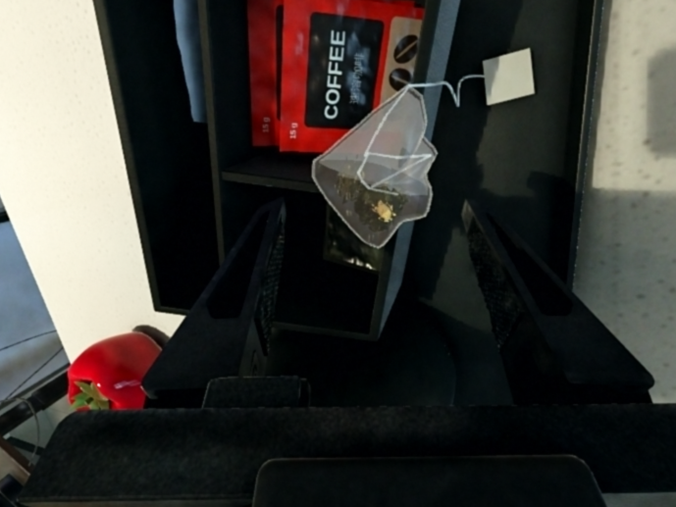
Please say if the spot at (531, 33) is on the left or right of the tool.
Right.
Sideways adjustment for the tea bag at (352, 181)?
0.007 m to the left.
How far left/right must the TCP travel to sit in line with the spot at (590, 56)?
0.094 m to the right.
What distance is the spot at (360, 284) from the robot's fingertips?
About 0.102 m.
